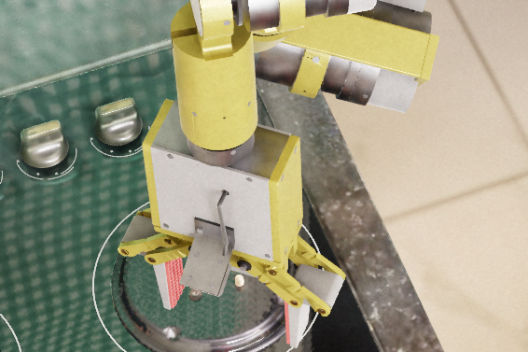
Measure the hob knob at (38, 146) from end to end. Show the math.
Real size ~ 4.0 cm
Endpoints: (20, 152), (66, 139)
Size in the image = sqrt((66 - 20)**2 + (152 - 139)**2) = 48 px
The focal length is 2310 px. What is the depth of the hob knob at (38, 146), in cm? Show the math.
Depth = focal length * real size / size in the image = 2310 * 4.0 / 48 = 192.5 cm
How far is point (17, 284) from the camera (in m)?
1.874
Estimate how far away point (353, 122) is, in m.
3.082
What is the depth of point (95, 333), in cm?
185.0
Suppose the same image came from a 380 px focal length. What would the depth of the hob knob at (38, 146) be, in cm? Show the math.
Depth = focal length * real size / size in the image = 380 * 4.0 / 48 = 31.7 cm
